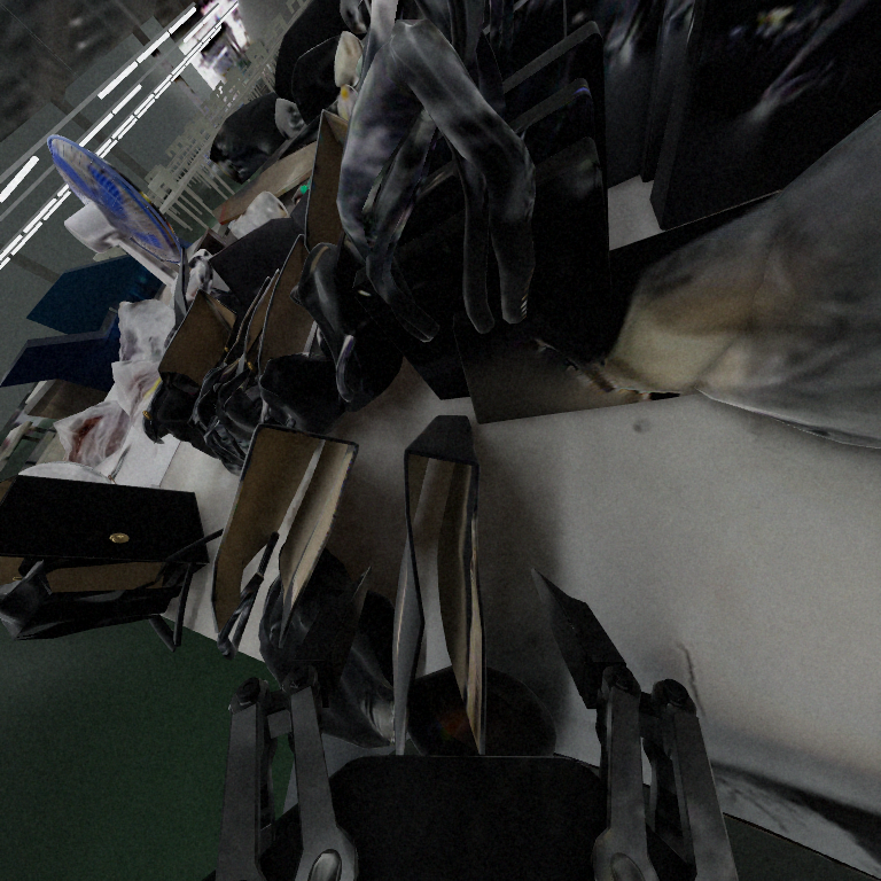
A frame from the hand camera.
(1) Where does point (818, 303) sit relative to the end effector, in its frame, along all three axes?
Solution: I'd say 213 mm to the right, 146 mm up and 34 mm forward.
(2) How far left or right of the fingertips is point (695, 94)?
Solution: Something like 217 mm to the right.
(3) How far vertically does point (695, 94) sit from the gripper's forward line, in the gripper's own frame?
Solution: Offset is 348 mm up.
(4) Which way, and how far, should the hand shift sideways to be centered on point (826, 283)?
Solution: About 209 mm to the right, I think.
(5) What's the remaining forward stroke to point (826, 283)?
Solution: Still 29 mm.
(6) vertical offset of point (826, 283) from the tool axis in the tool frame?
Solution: About 155 mm up.
